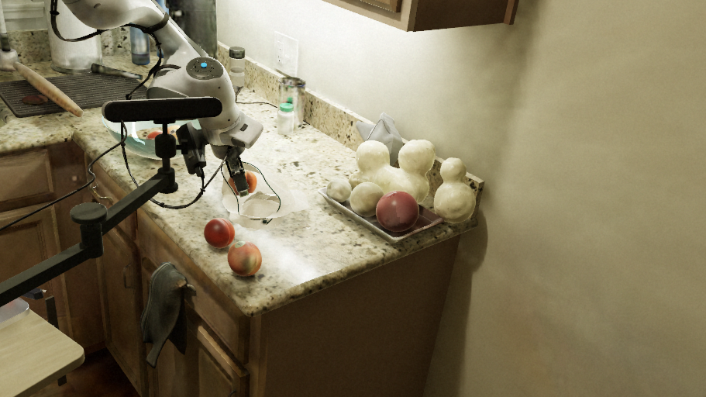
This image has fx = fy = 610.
Q: whether the white bag seen at <262, 200> is farther from the viewer than the small clear jar seen at <234, 53>
A: No.
Q: i need the depth for the grey towel seen at <162, 303>
No need to be exact.
A: 1.4 metres.
Q: What is the depth value of the spot at pixel <634, 1>? No need to be exact.
A: 1.1 metres.
Q: Depth of the spot at pixel <452, 192> from the viewer? No need to be exact.
A: 1.4 metres.
Q: I'd like the distance from the camera to the spot at pixel <314, 167>. No need to be exact.
A: 1.7 metres.
Q: I'm wondering how far the white bag seen at <262, 200> is from the small clear jar seen at <234, 53>. No need to be exact.
A: 0.9 metres.
Q: How far back from the lens is the spot at pixel <610, 265>? No need to be exact.
A: 1.3 metres.
